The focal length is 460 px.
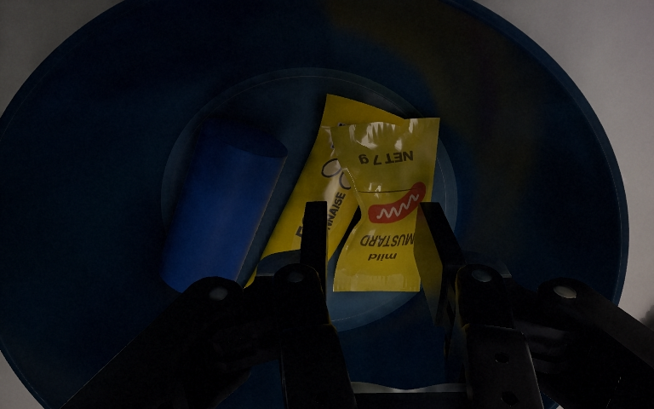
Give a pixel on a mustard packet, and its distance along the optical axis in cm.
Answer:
(370, 164), 16.4 cm

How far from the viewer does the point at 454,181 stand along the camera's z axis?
0.582 ft

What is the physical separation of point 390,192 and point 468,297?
6.6 centimetres

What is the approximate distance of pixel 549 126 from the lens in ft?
0.388

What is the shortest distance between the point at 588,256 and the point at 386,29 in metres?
0.086

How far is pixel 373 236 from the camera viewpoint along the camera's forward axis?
7.02 inches

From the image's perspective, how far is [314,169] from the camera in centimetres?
16.9

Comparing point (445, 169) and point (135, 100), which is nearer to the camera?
point (135, 100)

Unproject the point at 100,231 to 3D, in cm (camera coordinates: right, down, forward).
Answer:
(-7.6, 0.9, 15.4)

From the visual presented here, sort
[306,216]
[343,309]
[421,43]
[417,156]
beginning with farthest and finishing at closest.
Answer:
[343,309] → [417,156] → [306,216] → [421,43]

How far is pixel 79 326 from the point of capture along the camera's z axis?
0.150m

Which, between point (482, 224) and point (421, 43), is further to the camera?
point (482, 224)

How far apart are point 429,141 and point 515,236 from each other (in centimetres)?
4.4

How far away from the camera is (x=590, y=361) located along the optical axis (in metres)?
0.109

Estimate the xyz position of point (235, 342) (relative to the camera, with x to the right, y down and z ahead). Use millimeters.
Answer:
(-22, 34, 112)

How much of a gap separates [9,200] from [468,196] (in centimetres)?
14.6

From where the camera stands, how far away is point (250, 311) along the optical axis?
0.111 meters

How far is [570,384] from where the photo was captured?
0.370 feet

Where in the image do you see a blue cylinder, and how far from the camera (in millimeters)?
[236, 200], 150 millimeters
